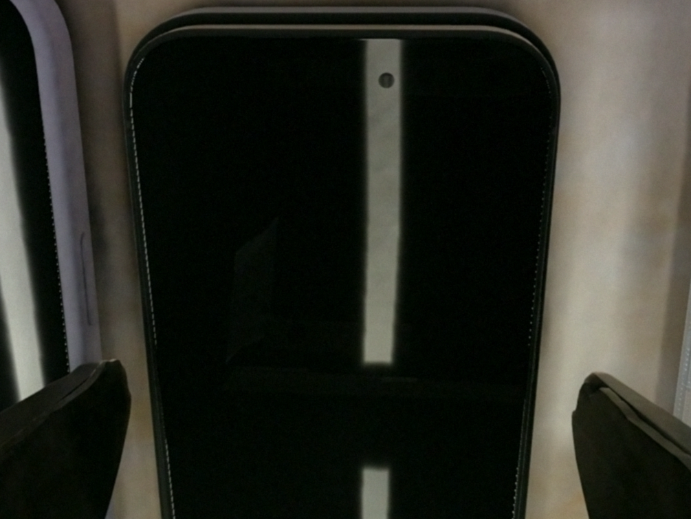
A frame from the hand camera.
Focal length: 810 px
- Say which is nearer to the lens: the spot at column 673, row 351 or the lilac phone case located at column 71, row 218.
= lilac phone case located at column 71, row 218
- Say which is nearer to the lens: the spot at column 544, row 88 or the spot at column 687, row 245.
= spot at column 544, row 88
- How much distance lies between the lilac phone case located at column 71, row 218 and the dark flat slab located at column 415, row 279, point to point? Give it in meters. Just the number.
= 0.062
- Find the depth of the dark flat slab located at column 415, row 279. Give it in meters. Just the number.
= 0.141
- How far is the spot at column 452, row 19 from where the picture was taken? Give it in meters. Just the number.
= 0.131
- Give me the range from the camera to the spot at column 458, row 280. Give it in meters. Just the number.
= 0.140
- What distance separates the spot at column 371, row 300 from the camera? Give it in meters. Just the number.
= 0.143
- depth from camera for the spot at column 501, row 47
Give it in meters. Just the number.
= 0.125
